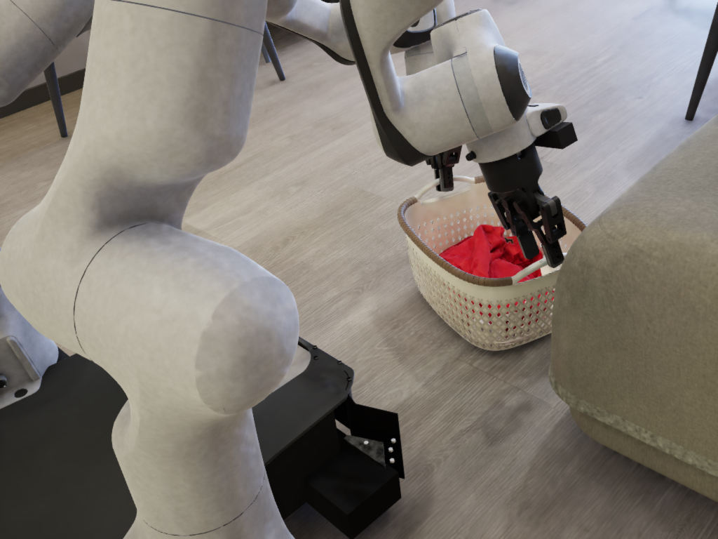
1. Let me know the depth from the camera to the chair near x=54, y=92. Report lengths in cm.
Around 201cm
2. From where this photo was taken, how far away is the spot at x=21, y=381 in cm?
Around 100cm
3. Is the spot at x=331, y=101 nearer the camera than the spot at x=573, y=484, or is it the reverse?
The spot at x=573, y=484
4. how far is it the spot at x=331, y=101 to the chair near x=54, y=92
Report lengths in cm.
Around 71cm
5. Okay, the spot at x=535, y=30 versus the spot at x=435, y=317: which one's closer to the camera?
The spot at x=435, y=317
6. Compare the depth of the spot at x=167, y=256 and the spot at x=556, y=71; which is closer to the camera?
The spot at x=167, y=256
